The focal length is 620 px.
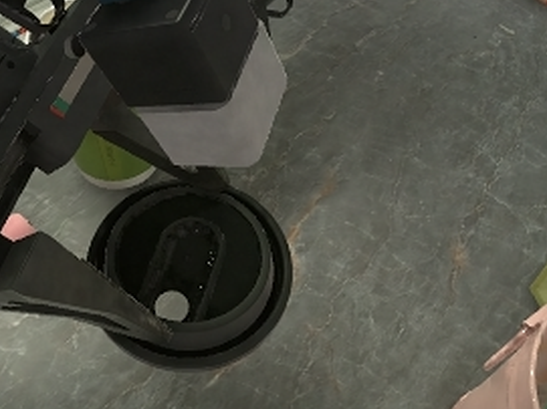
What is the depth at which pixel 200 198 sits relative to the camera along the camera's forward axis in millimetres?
271

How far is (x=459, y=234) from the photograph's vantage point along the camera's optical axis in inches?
16.24

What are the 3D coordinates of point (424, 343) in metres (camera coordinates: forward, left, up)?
(0.364, -0.093, -0.082)

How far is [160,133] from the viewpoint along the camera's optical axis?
15.1 centimetres

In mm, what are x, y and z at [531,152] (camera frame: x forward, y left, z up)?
(465, -205, 43)

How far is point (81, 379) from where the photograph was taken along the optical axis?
33.0 cm

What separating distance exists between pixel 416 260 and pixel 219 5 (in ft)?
0.969

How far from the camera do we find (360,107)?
473 millimetres

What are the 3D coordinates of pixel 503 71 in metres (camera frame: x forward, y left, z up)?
(0.519, -0.204, 0.117)

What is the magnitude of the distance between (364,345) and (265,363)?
0.197ft

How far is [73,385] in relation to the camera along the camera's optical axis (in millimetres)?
327

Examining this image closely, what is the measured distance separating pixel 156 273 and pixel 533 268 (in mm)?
272

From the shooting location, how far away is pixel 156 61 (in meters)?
0.131

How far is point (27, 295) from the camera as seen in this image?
0.552 ft

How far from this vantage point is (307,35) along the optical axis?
0.520 meters
